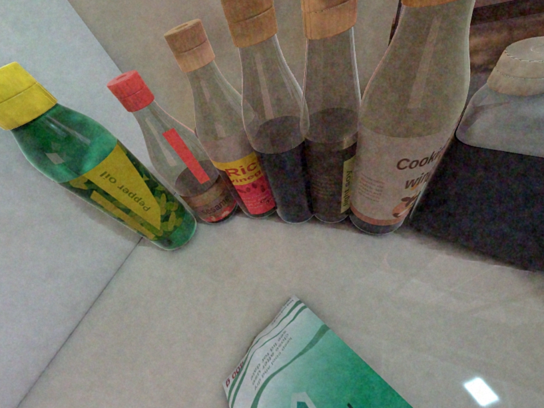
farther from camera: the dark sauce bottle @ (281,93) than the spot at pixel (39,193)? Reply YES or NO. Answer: NO
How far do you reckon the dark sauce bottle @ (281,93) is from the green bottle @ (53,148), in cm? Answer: 19.9
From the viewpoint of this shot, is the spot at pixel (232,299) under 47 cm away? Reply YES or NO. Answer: YES
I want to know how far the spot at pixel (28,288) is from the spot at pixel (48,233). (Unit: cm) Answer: 6.7
